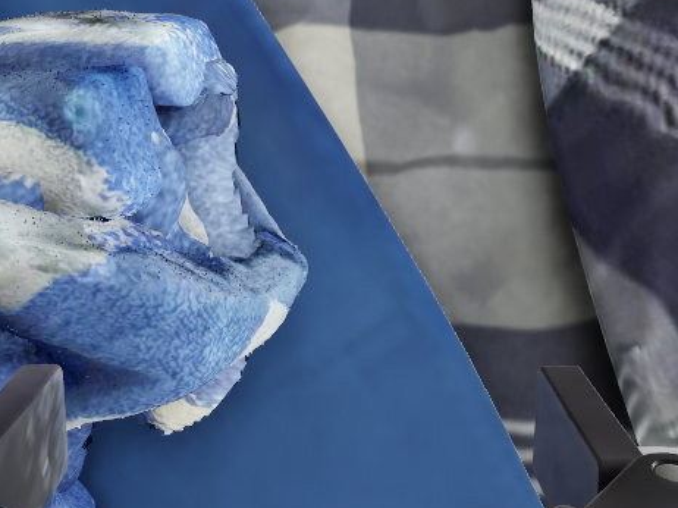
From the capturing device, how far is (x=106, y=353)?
0.289 m

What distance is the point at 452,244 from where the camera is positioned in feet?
1.463

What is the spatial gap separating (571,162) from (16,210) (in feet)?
0.847

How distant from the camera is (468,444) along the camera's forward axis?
406 mm

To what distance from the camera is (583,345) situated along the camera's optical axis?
447mm

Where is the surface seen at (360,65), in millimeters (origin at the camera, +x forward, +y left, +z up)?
(467, -12, 104)

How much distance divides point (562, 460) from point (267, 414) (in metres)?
0.274

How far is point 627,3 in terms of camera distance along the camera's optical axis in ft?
1.364

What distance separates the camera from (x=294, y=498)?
397 millimetres

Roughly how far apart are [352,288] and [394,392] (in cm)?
5.2

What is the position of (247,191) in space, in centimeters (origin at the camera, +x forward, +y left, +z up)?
(37.2, 4.0, 2.7)

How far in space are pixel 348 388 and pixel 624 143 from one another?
0.172 metres

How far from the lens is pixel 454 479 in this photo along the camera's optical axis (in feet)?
1.321

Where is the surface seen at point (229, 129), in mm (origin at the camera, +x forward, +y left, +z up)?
(348, 45, 51)

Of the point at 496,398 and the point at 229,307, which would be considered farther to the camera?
the point at 496,398

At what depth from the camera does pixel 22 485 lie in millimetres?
137

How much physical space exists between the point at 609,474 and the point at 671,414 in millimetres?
293

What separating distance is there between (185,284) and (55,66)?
3.74 inches

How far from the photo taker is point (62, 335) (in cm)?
28.3
